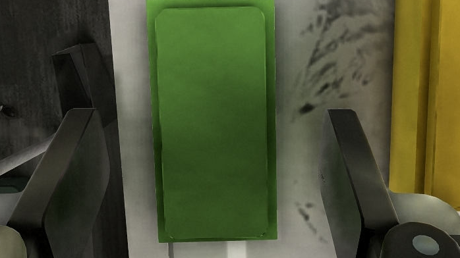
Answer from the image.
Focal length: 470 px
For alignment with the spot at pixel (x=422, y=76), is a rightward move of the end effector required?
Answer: Yes.
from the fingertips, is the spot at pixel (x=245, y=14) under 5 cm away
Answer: Yes.
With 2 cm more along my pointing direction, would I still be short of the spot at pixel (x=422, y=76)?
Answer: No.
